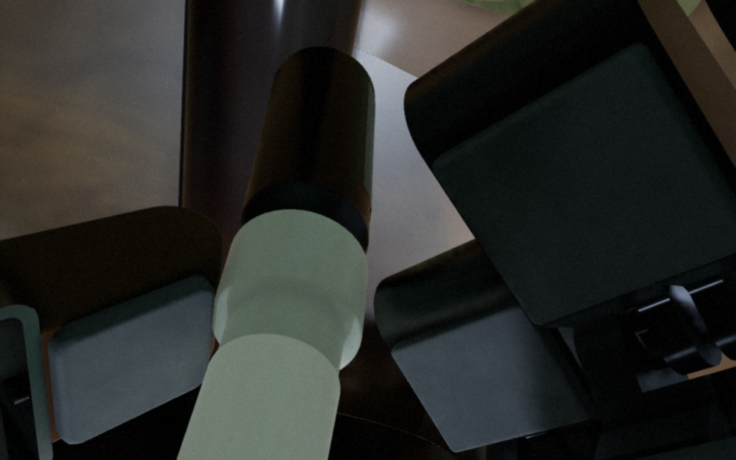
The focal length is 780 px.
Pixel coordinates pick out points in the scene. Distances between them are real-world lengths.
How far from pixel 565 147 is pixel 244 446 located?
0.167 ft

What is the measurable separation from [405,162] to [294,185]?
0.690 ft

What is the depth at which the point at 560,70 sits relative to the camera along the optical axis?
78mm

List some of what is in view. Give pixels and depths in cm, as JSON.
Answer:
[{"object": "small bottle", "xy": [295, 284], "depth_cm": 11.3}]

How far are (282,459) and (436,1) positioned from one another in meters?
0.229

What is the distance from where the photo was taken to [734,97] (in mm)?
88

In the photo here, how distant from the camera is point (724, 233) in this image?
7.6 centimetres

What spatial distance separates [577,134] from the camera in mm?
78

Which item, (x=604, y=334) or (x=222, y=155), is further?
(x=222, y=155)

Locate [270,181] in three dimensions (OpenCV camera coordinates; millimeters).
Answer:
(-17, -8, 132)

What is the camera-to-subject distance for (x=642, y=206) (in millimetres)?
78

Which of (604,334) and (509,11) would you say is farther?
(509,11)

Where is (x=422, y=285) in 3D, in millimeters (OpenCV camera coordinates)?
(9, 9, 123)

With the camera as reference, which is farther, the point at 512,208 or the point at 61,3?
the point at 61,3

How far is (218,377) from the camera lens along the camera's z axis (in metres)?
0.103

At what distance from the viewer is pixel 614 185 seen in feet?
0.258

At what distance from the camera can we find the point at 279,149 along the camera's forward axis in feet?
0.455

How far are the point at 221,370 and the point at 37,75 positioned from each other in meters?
0.265
